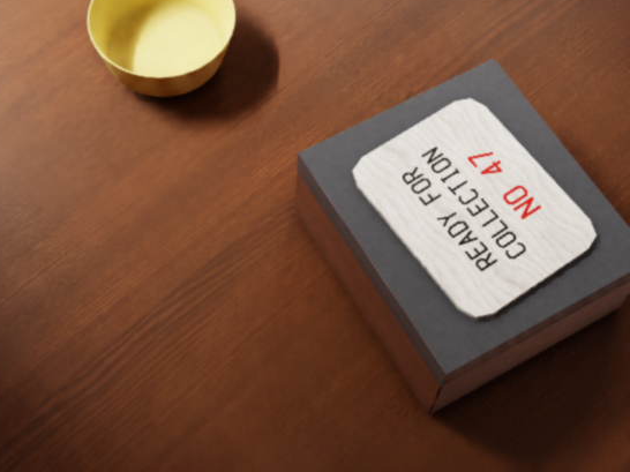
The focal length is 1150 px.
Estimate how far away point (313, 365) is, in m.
0.836
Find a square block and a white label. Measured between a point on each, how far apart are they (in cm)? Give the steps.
Square block: pixel (593, 284), depth ≈ 77.5 cm
White label: pixel (452, 166), depth ≈ 81.3 cm
Difference in the image plane ≈ 11.9 cm
Depth difference = 81.3 - 77.5 = 3.8 cm
Total distance = sqrt(difference in the image plane^2 + depth difference^2) = sqrt(11.9^2 + 3.8^2) = 12.5 cm
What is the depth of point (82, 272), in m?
0.870
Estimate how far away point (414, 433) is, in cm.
81.3
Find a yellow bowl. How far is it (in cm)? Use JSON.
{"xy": [140, 29], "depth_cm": 97.5}
